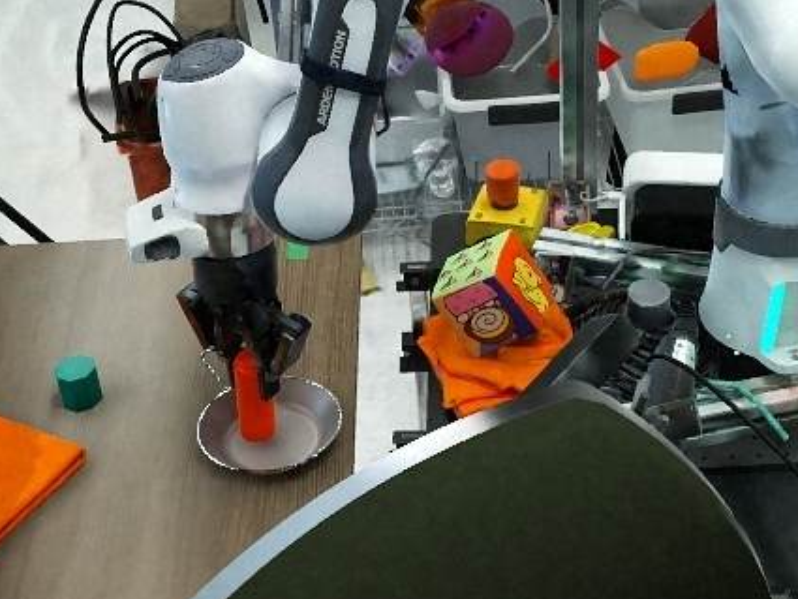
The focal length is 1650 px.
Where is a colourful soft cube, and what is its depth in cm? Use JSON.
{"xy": [470, 286], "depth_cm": 155.7}
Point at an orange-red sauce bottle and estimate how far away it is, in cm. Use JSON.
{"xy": [258, 414], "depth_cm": 155.7}
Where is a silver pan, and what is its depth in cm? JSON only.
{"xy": [308, 430], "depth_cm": 159.9}
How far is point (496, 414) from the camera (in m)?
1.064
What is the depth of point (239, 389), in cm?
154.5
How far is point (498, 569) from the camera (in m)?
1.000
